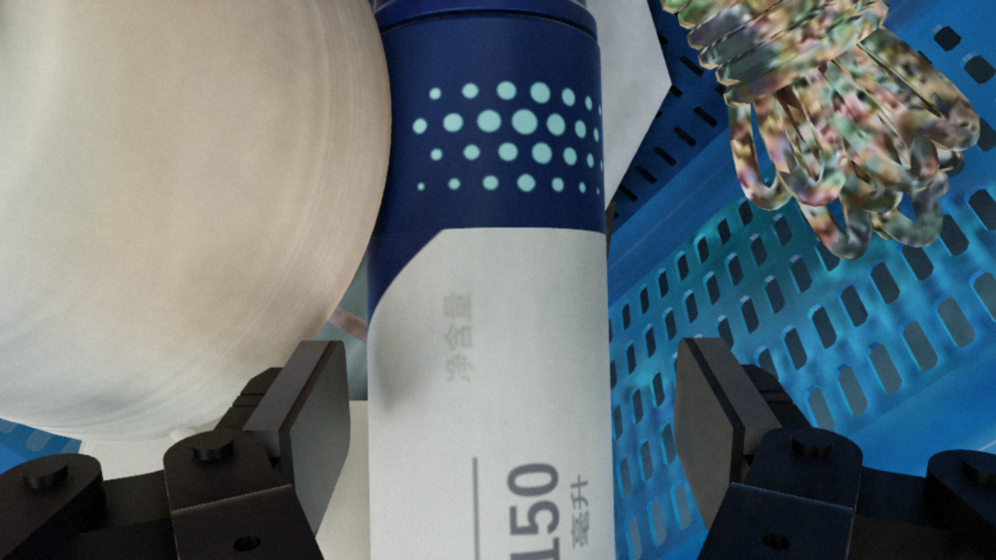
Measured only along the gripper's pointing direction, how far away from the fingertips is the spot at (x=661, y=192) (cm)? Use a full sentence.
The gripper's remaining advance to be level with the spot at (x=661, y=192) is 9.8 centimetres.
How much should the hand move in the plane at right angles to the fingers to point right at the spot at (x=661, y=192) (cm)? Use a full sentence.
Before approaching the spot at (x=661, y=192), the arm must first move 4.2 centimetres right and 1.6 centimetres up.
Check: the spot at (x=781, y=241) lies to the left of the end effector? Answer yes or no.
No.
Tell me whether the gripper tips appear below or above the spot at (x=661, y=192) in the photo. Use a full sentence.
In the photo, the gripper tips are below the spot at (x=661, y=192).
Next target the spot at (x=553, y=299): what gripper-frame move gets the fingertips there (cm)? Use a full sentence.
To land the fingertips on the spot at (x=553, y=299), translate the gripper 0.8 centimetres right, 1.5 centimetres up and 0.8 centimetres forward.
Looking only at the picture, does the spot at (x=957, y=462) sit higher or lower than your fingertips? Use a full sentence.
The spot at (x=957, y=462) is lower in the picture.
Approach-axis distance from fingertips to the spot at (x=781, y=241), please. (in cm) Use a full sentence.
For the fingertips to be even with the spot at (x=781, y=241), the arm must advance 9.9 centimetres.
